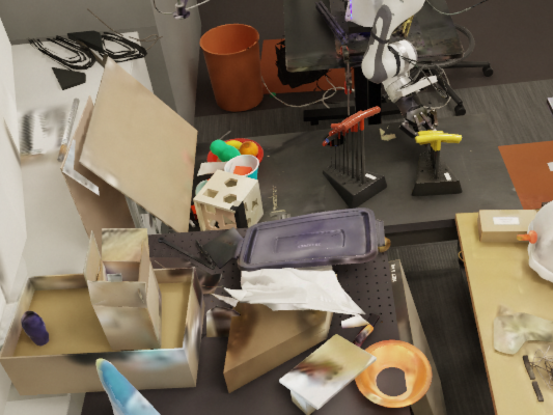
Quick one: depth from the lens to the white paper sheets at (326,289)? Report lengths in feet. 5.7 feet
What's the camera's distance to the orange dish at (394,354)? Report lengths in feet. 5.6 feet
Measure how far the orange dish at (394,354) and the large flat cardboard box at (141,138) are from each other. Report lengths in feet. 3.4 feet
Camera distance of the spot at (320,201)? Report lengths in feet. 7.4 feet
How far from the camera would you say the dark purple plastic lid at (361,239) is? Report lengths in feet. 6.3 feet
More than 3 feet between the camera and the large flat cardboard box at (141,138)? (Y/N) Y
